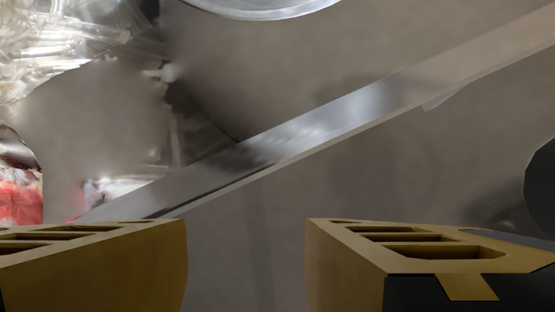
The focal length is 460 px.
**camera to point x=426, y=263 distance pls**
approx. 3.9 cm

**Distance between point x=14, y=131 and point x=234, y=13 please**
approx. 20.8 cm

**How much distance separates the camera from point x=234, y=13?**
approx. 35.2 cm

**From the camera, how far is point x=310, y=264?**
approx. 8.9 cm

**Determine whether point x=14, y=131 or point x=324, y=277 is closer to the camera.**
point x=324, y=277

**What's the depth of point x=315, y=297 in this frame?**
approx. 8.1 cm

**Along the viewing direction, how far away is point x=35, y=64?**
approx. 38.5 cm

